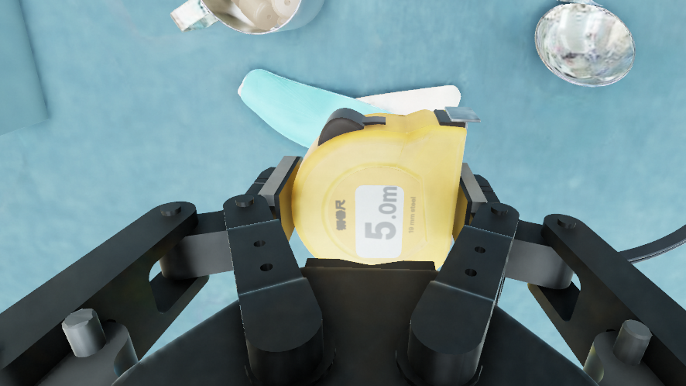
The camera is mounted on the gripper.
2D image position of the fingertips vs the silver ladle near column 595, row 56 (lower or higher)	lower
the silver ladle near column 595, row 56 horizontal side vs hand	right
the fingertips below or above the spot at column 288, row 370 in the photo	above
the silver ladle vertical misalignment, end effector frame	3.0 cm up
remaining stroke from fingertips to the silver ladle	16.3 cm
